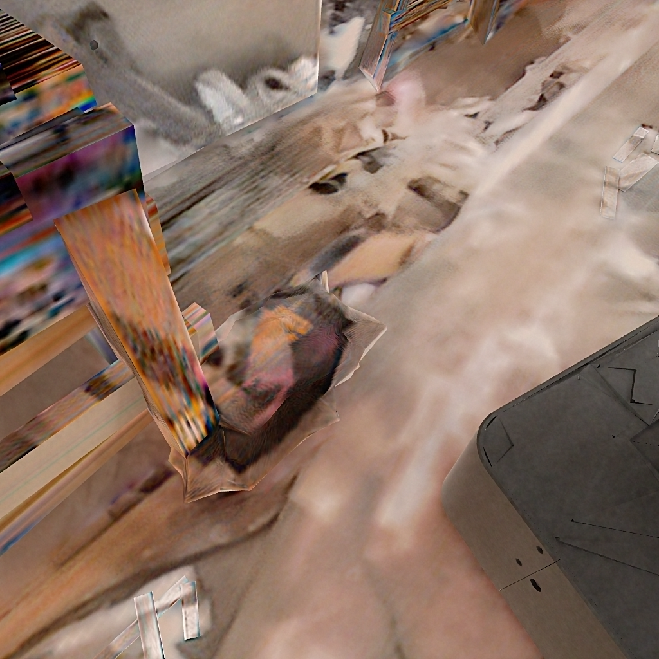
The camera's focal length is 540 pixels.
what depth is the wooden sawhorse at pixel 379,48 at
Tell me briefly. Answer: About 122.0 cm from the camera.
What's the depth of the dark bag at pixel 266,408 in this frame? Tell me briefly. Answer: 67.7 cm or so.
How far does the pale flat strip at pixel 623,150 lie from the point of view of this shot? Tell me briefly. Answer: That's 123.0 cm.
How far off is the spot at pixel 560,528 from whoever took this picture? Tell me briefly. Answer: Estimated at 53.3 cm.
which is deeper the pale flat strips at pixel 147,604 or the spot at pixel 392,24
Tell me briefly. Answer: I'd go with the spot at pixel 392,24.
what is distance between the pale flat strips at pixel 147,604 and the pale flat strip at pixel 623,150
Tell me briefly. Answer: Around 129.0 cm.
Depth of the spot at pixel 183,591 from the viewer? Tell me briefly. Answer: The spot at pixel 183,591 sits about 68.1 cm away.
